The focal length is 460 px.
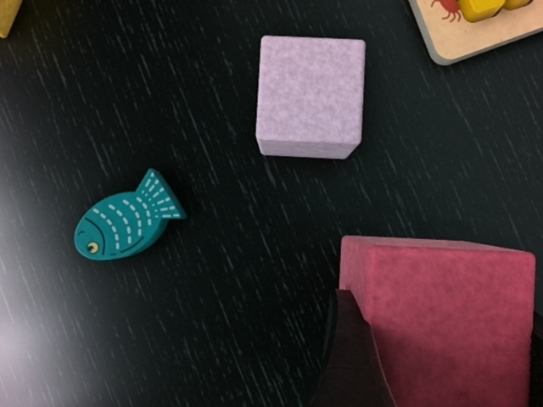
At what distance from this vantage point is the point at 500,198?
0.177m

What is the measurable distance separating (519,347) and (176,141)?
0.443ft

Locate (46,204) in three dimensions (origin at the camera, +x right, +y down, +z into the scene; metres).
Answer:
(-0.089, 0.001, 0.182)

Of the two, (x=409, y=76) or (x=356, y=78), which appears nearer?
(x=356, y=78)

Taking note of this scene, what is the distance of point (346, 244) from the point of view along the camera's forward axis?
122 millimetres

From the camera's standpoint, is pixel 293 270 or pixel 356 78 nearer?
pixel 356 78

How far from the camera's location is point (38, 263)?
0.593 ft

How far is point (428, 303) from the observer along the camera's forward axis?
3.82 inches

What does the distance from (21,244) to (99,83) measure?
0.232 ft

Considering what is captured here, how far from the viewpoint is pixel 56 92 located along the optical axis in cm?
18.4

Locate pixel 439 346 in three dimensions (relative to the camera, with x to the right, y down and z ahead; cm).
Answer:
(3.5, 3.0, 9.7)

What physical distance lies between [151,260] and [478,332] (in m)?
0.122

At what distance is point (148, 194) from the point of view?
6.69 inches

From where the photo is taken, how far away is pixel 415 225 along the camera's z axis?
17.7cm

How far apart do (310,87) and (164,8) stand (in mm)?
78

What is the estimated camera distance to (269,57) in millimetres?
148
